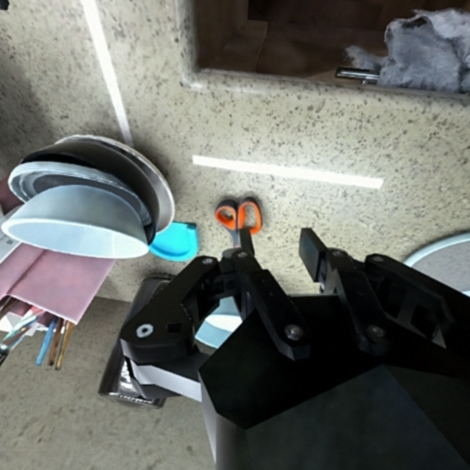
the spot at [169, 203] lateral offset from the fingertips: Left: 12.1cm
TCP vertical move in camera frame for the spot at [131, 28]: Up
jaw tip to the pale blue bowl seen at [72, 217] distance: 19.4cm
the spot at [169, 203] along-axis distance ahead of gripper: 18.8cm
the spot at [131, 28] side-to-side offset from the fingertips: Left: 12.2cm
fingertip advance needed to reach the spot at [131, 28]: 12.8cm
